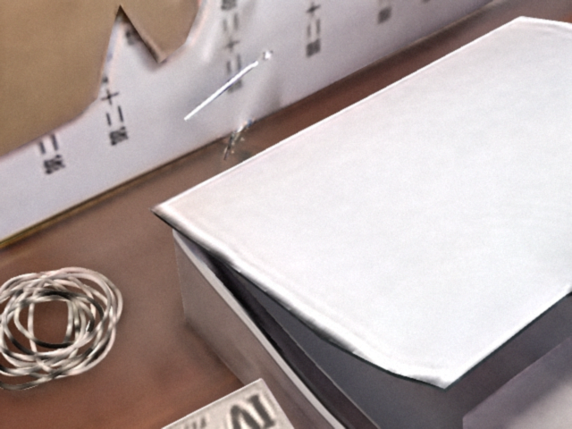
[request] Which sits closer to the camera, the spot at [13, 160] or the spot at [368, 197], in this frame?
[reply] spot at [368, 197]
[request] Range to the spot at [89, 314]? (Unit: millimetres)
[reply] 335
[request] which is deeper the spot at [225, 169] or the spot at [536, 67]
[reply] spot at [225, 169]
